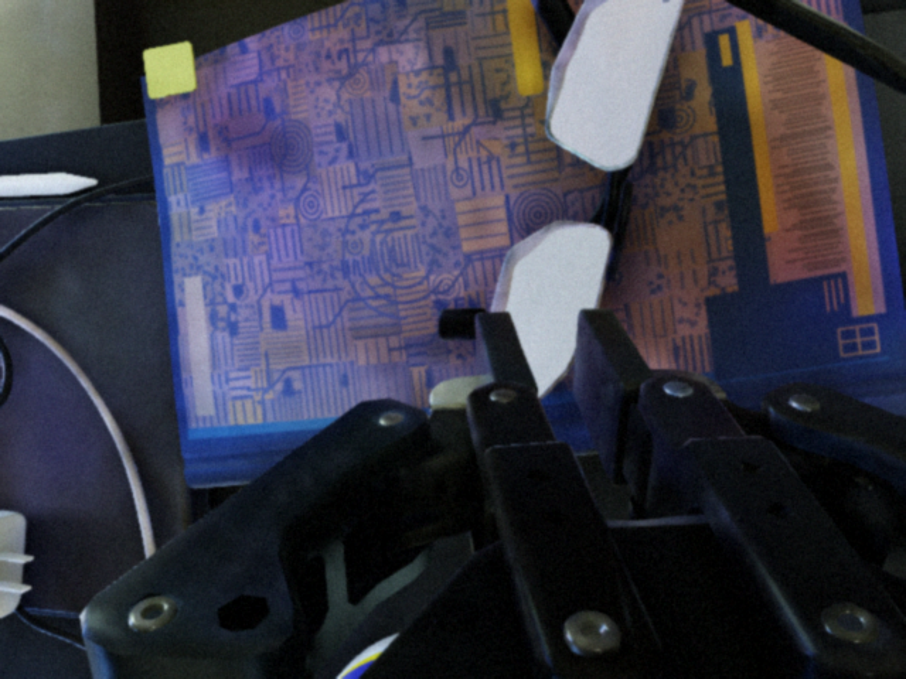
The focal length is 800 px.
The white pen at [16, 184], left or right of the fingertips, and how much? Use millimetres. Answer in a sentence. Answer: Lining my fingers up with the white pen at [16, 184] takes a sideways move of 199 mm to the left.
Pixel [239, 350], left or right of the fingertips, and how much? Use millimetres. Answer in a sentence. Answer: Lining my fingers up with pixel [239, 350] takes a sideways move of 89 mm to the left.
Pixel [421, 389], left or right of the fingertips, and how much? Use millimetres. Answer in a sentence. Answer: Lining my fingers up with pixel [421, 389] takes a sideways move of 25 mm to the left.
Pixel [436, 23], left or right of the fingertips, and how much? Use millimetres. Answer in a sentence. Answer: Lining my fingers up with pixel [436, 23] takes a sideways move of 17 mm to the left.
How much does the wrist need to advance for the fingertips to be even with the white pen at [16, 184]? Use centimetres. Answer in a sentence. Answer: The gripper's remaining advance to be level with the white pen at [16, 184] is 20.4 cm.
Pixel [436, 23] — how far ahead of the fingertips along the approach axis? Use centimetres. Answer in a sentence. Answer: The forward offset of pixel [436, 23] from the gripper's fingertips along the tool axis is 12.4 cm.
